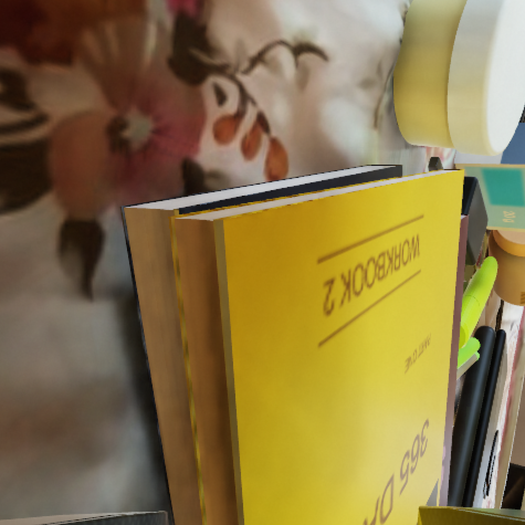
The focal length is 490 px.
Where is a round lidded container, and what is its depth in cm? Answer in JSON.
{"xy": [415, 116], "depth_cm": 19.0}
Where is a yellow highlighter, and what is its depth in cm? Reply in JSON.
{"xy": [479, 289], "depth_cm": 32.4}
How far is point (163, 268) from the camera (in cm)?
9.4
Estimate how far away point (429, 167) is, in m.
0.22
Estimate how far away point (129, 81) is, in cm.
10.2
